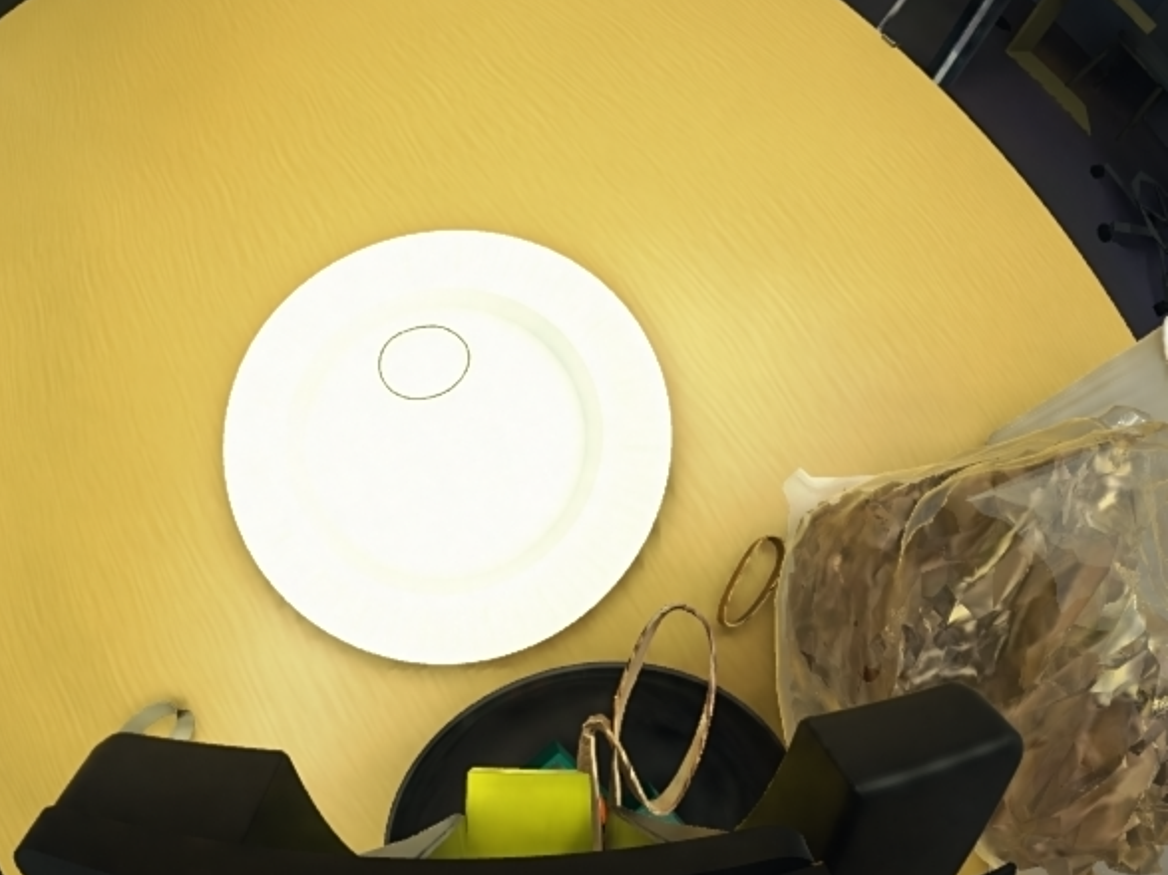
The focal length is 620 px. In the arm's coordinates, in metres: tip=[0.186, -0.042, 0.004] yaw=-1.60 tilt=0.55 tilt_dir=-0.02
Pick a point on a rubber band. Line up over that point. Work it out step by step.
Rubber band: pixel (621, 697)
Where the gripper would land: (531, 815)
Error right in the picture ≈ 0.024 m
Error up in the picture ≈ 0.033 m
Picture right, in the arm's axes = (cos(yaw), sin(yaw)) = (cos(-1.60), sin(-1.60)) = (-0.029, -1.000)
Picture up, in the arm's axes = (-sin(yaw), cos(yaw)) = (1.000, -0.029)
Move = error right × picture right + error up × picture up = 0.024 × (-0.029, -1.000) + 0.033 × (1.000, -0.029) = (0.032, -0.025) m
Goal = tip + move = (0.186, -0.042) + (0.032, -0.025) = (0.218, -0.067) m
Length of the move = √(0.032² + (-0.025)²) = 0.041 m
Lined up before moving (within 0.02 m)? 0.041 ≥ 0.02, so no
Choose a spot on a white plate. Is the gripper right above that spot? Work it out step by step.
White plate: pixel (512, 460)
Where the gripper would land: (531, 815)
Error right in the picture ≈ 0.001 m
Error up in the picture ≈ 0.132 m
Picture right, in the arm's axes = (cos(yaw), sin(yaw)) = (cos(-1.60), sin(-1.60)) = (-0.029, -1.000)
Picture up, in the arm's axes = (-sin(yaw), cos(yaw)) = (1.000, -0.029)
Move = error right × picture right + error up × picture up = 0.001 × (-0.029, -1.000) + 0.132 × (1.000, -0.029) = (0.132, -0.005) m
Goal = tip + move = (0.186, -0.042) + (0.132, -0.005) = (0.318, -0.047) m
Length of the move = √(0.132² + (-0.005)²) = 0.132 m
Lined up (within 0.02 m)? 0.132 ≥ 0.02, so no
